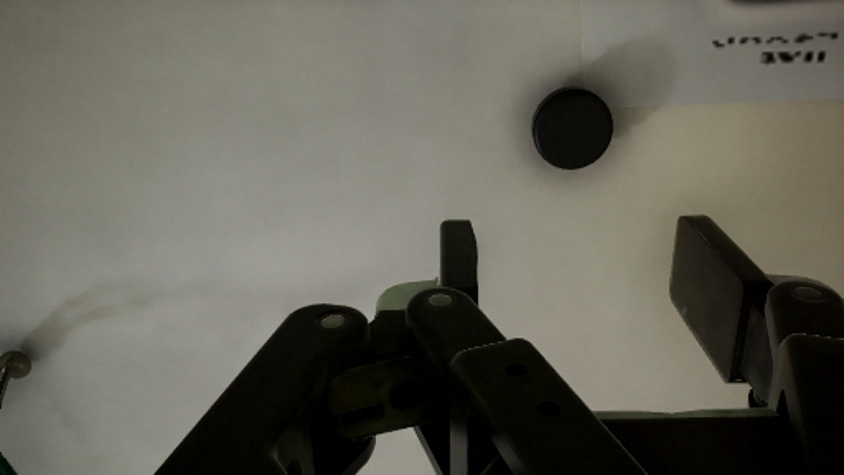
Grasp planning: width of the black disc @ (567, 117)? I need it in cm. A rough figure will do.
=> About 2 cm, judging by the image.
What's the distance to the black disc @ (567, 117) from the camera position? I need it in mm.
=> I'd say 187 mm.
